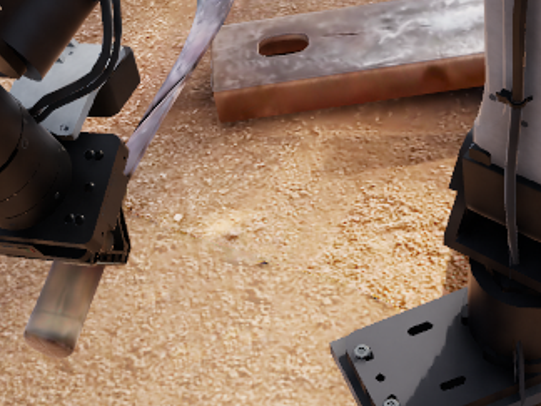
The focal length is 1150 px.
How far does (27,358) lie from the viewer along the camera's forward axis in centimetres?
77.6

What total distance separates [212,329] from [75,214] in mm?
200

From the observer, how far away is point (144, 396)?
2.447 ft

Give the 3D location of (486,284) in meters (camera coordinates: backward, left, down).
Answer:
(-0.625, -0.115, 0.044)

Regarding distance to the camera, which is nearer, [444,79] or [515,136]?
[515,136]

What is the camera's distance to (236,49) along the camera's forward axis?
90.5cm

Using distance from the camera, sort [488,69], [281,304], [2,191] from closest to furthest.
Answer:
[488,69] < [2,191] < [281,304]

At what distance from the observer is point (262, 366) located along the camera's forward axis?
0.751 m

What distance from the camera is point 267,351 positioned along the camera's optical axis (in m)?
0.758

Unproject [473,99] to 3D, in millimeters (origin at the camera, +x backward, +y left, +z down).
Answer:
(-891, -155, -79)

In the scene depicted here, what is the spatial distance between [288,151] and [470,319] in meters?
0.255

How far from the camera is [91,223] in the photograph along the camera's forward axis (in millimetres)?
597

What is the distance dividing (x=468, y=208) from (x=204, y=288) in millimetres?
241

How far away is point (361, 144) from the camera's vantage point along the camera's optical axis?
0.873 m

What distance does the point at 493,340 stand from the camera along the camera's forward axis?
65.0 centimetres

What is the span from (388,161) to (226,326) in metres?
0.183

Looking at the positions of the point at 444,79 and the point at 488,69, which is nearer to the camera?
the point at 488,69
